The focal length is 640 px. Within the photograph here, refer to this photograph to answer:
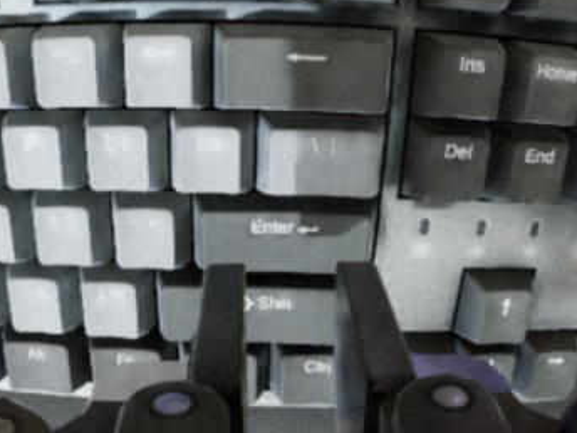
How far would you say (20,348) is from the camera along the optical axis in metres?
0.152

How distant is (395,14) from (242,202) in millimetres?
52

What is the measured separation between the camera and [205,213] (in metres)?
0.137

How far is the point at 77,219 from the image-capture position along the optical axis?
0.450ft

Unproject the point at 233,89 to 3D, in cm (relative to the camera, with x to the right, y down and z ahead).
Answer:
(-1.1, -2.5, 12.3)

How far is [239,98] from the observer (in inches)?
4.89

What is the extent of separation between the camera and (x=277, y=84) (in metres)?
0.124

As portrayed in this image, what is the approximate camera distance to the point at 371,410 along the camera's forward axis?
0.076 metres

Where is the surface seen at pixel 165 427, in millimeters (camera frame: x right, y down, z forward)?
(-12, 21, 62)

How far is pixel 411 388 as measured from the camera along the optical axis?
0.069m

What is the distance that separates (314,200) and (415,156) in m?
0.024

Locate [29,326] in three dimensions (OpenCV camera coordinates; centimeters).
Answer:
(-6.3, 2.7, 14.8)

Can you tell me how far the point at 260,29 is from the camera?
12.4 cm

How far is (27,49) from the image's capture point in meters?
0.125
